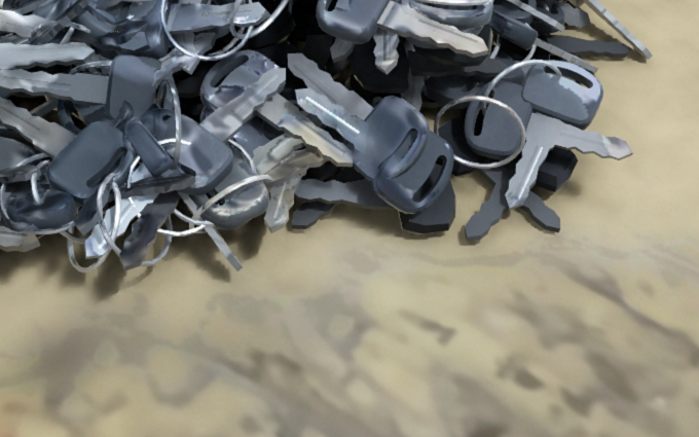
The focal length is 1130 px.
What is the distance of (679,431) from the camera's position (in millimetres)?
314

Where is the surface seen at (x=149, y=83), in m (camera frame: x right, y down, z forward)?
(-0.059, -0.040, 0.333)

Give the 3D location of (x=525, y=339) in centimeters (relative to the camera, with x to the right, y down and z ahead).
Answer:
(5.1, 3.5, 32.8)

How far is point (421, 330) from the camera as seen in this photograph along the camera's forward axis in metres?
0.326

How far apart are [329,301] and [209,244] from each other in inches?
1.60

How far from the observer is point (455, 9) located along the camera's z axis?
1.113ft

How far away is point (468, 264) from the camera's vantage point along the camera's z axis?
0.345m

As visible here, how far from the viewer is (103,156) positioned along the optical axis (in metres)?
0.318

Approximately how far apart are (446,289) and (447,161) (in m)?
0.038

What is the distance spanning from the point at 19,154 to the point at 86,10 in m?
0.050

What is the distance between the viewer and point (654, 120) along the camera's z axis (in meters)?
0.401

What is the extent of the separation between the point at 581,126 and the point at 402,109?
6.2 centimetres

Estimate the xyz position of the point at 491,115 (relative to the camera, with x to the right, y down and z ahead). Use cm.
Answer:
(4.6, -3.3, 36.3)

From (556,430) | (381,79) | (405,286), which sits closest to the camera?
(556,430)

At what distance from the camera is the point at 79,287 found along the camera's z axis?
32.0 cm

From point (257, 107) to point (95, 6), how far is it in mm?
60

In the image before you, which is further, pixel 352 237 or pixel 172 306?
pixel 352 237

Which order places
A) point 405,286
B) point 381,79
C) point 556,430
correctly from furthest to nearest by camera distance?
point 381,79 > point 405,286 > point 556,430

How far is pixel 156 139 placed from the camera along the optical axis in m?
0.323

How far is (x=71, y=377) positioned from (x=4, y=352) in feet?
0.066

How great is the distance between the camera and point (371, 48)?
0.370 m

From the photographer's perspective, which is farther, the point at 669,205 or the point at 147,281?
the point at 669,205
